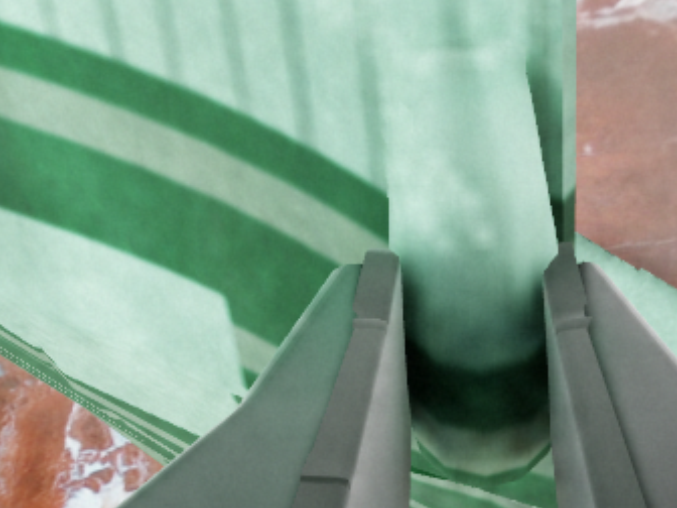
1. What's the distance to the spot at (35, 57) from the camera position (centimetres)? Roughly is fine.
About 18 cm from the camera.
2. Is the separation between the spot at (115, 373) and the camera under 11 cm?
no
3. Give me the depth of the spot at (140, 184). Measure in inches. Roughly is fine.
7 in from the camera.
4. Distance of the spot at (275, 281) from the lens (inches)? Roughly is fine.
The spot at (275, 281) sits about 7 in away.
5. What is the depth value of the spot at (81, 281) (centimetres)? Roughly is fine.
It's roughly 21 cm from the lens.
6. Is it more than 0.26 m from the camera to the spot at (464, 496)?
no
